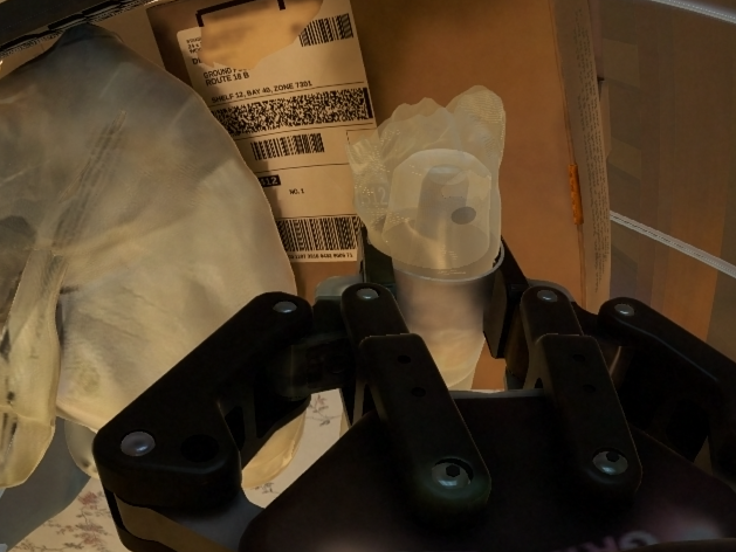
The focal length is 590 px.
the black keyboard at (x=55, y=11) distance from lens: 0.22 metres
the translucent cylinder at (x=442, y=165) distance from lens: 0.14 metres
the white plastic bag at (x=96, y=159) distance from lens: 0.23 metres
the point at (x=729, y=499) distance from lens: 0.08 metres
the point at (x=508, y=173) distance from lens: 0.30 metres
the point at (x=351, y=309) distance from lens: 0.12 metres
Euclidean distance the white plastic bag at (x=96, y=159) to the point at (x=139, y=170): 0.02 metres
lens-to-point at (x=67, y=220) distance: 0.22 metres
